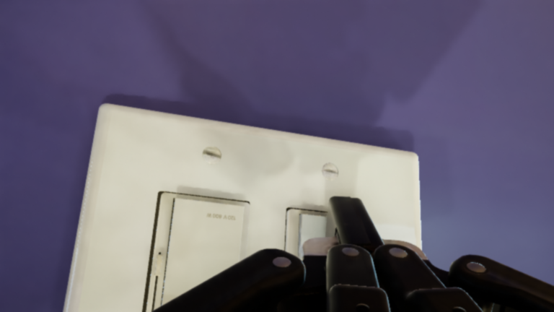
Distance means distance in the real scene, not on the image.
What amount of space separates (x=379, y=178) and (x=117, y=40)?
112 mm

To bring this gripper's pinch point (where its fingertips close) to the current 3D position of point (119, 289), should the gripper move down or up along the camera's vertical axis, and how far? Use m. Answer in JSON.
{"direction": "down", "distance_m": 0.018}

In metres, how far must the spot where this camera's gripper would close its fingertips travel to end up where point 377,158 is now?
0.036

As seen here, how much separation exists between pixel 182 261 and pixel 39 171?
5.5 centimetres

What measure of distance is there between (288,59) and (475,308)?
131 millimetres

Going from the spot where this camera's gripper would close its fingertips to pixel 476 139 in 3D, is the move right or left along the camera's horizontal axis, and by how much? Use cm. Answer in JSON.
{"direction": "right", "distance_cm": 6.9}

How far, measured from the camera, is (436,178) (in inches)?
8.26

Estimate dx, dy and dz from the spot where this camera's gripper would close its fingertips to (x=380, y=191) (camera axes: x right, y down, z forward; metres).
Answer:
(0.018, -0.010, 0.018)

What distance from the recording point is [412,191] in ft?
0.635

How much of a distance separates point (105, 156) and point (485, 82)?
7.04 inches

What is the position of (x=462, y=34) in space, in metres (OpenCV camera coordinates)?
(0.091, -0.060, 0.239)

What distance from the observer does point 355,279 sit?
4.38 inches

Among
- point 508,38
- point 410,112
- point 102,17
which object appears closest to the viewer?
point 102,17

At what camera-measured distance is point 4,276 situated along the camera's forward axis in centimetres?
14.6

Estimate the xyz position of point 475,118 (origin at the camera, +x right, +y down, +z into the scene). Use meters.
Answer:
(0.093, -0.017, 0.227)

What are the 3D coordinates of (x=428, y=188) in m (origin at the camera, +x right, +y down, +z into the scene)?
(0.065, 0.014, 0.207)

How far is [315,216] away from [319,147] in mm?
28

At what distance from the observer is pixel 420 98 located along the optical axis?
21.9 centimetres

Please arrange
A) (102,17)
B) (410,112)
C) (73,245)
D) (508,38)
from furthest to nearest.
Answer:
(508,38) → (410,112) → (102,17) → (73,245)

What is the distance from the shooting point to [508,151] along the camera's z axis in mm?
228

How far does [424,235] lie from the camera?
0.655 feet

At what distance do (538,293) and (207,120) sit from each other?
0.383 feet

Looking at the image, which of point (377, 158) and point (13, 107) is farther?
point (377, 158)

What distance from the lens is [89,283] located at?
149 millimetres

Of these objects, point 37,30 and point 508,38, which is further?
point 508,38

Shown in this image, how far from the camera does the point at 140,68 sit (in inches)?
7.02

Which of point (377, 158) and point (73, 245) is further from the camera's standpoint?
point (377, 158)
